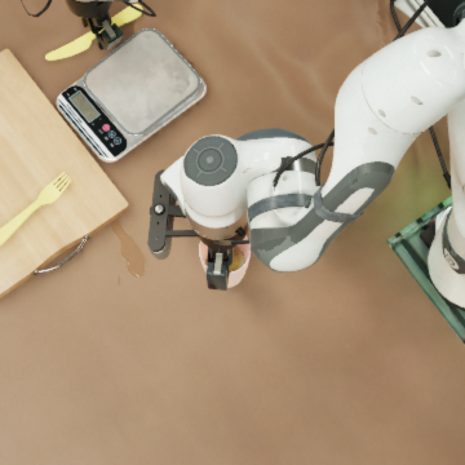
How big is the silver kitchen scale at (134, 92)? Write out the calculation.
Actual size ≈ 20.0 cm
Edge pixels: (80, 134), (181, 55)
Size in pixels = √((181 − 80)² + (134 − 55)²) = 128 px
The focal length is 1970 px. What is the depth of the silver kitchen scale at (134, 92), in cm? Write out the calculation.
Distance = focal length × actual size ÷ size in pixels = 1970 × 20.0 ÷ 128 = 307.8 cm
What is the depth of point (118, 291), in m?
2.95
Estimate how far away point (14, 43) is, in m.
3.11
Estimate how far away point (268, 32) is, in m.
3.08
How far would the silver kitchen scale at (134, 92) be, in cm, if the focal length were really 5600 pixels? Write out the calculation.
Distance = focal length × actual size ÷ size in pixels = 5600 × 20.0 ÷ 128 = 875.0 cm
